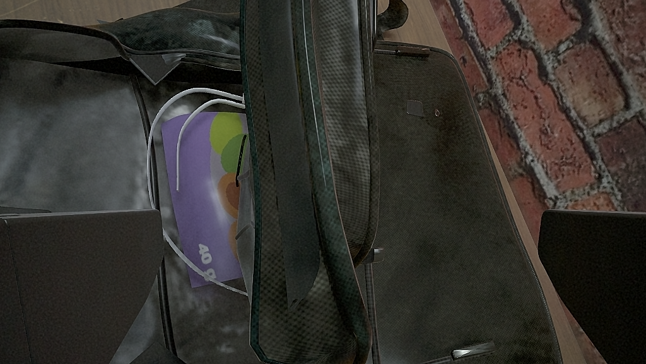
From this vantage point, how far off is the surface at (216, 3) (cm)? about 59cm
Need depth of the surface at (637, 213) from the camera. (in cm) about 9cm
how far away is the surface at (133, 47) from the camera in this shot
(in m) about 0.44m
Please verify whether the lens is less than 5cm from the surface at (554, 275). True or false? false
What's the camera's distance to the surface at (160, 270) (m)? about 0.39m
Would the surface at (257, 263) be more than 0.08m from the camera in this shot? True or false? true
